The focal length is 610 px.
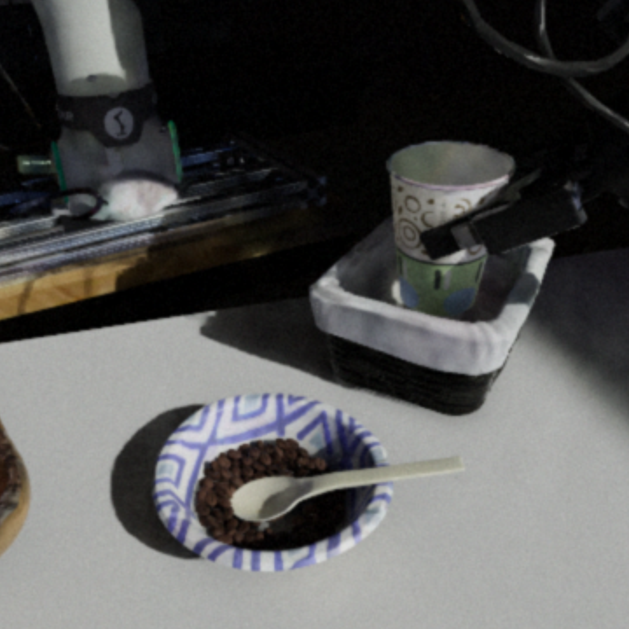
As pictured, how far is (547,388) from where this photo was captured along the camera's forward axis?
1.721 feet

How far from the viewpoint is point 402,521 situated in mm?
403

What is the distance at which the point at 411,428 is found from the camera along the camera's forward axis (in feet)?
1.571

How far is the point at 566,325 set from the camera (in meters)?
0.606

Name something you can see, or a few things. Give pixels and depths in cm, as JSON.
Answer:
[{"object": "coffee beans", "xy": [210, 498], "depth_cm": 39.4}, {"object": "patterned paper bowl", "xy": [186, 444], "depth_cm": 41.2}, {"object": "white spoon", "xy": [282, 491], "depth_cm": 40.4}, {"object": "basket", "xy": [385, 369], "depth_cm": 49.5}]

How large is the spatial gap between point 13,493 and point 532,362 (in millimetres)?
424

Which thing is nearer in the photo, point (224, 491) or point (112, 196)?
point (224, 491)

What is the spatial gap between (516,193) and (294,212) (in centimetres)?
44.7

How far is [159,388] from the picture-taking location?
1.686 ft

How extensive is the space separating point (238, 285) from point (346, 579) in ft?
1.611

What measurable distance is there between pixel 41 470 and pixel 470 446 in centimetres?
31.5

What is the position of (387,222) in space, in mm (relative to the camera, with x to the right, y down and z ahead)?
(64, -86, 594)

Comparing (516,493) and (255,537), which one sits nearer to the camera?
(255,537)

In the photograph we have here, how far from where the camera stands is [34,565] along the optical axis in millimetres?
359

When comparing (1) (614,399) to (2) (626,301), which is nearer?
(1) (614,399)

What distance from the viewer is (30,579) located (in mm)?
350

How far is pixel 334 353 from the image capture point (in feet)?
1.680

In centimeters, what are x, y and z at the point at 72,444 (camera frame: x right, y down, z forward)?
(-18.8, 10.1, 45.2)
